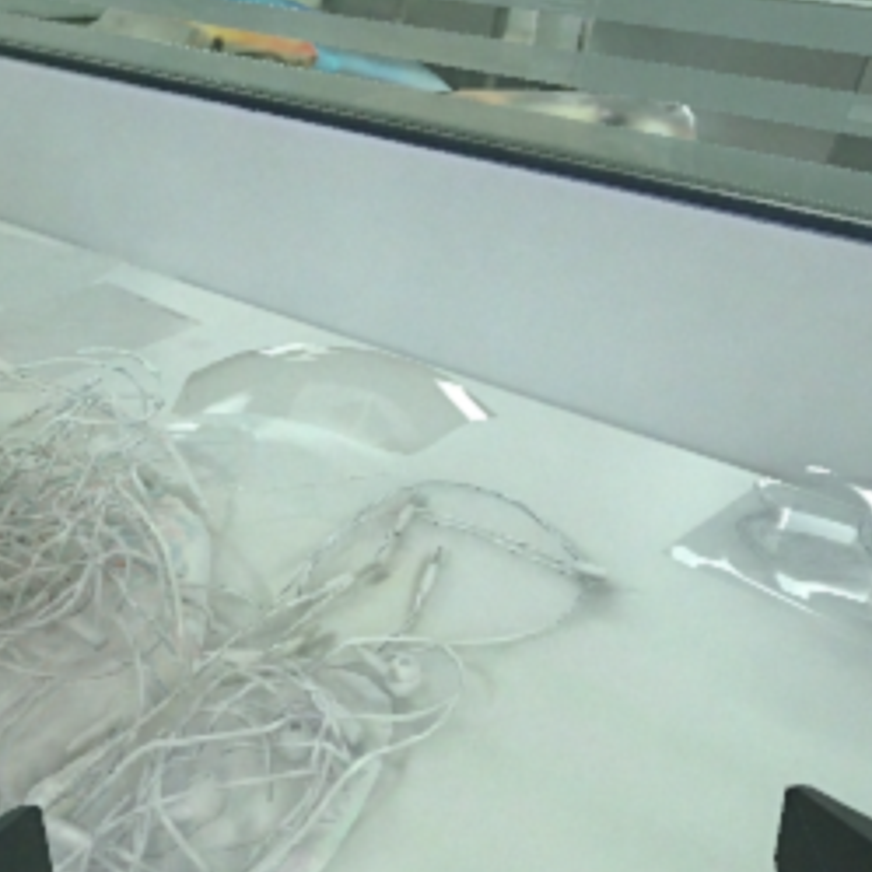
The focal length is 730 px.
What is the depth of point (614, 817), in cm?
22.5
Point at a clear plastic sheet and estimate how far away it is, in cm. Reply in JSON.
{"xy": [362, 407], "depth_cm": 37.8}
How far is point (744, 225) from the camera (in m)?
0.350
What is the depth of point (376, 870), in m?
0.205
